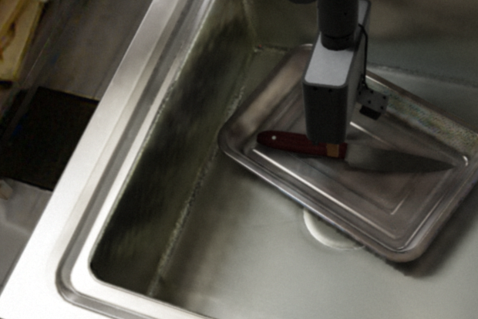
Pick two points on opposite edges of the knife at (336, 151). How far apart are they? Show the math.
Physical span ≈ 23.3 cm
Edges: (256, 137), (439, 171)
Apparent span = √((439 − 256)² + (171 − 137)²) = 186 px
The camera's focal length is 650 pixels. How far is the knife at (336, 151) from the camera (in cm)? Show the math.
Depth = focal length × physical span / apparent span = 650 × 23.3 / 186 = 81.4 cm
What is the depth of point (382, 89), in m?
0.837
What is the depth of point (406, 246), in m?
0.770
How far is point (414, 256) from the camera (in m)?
0.732
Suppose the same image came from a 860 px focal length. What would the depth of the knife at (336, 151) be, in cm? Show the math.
Depth = focal length × physical span / apparent span = 860 × 23.3 / 186 = 107.7 cm
